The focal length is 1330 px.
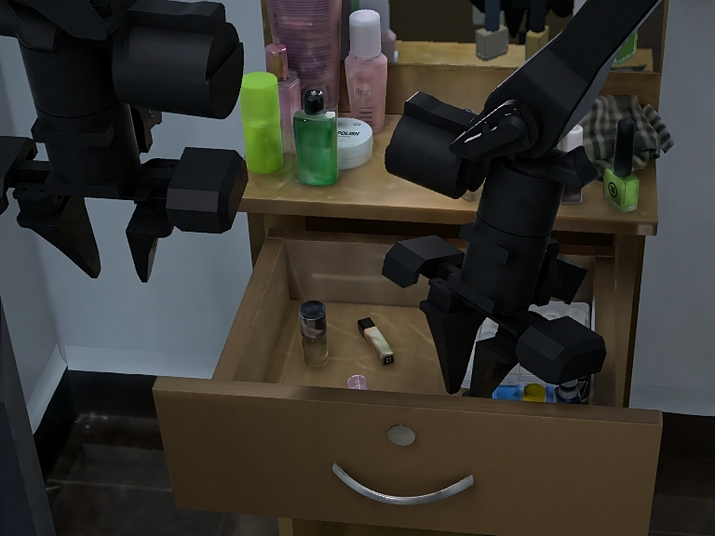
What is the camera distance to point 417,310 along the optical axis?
1.237 m

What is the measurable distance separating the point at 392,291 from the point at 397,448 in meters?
0.251

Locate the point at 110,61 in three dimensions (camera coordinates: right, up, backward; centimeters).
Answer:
(-14.5, 12.1, -78.1)

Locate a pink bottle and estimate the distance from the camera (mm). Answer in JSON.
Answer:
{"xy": [370, 92], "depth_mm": 1250}

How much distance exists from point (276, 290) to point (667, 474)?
0.790m

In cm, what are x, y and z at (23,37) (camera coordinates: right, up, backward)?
(-19.5, 13.5, -77.8)

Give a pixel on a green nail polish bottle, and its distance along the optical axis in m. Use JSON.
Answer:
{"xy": [625, 201], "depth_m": 1.133}

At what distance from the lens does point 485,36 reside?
124.2 cm

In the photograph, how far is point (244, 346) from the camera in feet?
3.595

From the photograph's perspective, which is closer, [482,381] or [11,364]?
[482,381]

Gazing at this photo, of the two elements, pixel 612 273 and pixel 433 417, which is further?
pixel 612 273

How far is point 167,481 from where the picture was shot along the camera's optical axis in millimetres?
1787

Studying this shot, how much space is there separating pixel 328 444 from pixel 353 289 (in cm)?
24.8

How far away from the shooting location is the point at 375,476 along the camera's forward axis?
1.035m

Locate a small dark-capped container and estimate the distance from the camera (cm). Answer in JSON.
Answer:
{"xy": [319, 346], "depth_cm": 116.3}

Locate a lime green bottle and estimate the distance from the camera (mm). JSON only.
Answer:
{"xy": [265, 146], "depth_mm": 1200}

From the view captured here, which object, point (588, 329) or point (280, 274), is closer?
point (588, 329)

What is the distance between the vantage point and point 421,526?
41.82 inches

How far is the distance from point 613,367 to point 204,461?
1.088ft

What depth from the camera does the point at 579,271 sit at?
1.028m

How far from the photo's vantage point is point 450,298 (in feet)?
3.317
